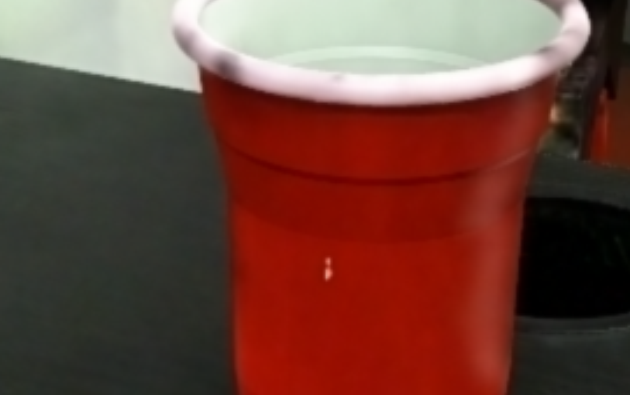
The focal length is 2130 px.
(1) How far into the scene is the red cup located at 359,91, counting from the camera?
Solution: roughly 37.5 cm
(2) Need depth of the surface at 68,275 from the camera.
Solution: roughly 53.1 cm
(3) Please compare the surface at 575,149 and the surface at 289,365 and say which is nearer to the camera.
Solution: the surface at 289,365
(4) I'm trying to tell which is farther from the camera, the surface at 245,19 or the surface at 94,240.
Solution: the surface at 94,240
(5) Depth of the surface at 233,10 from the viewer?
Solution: roughly 43.1 cm
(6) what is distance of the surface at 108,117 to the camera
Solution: roughly 62.8 cm
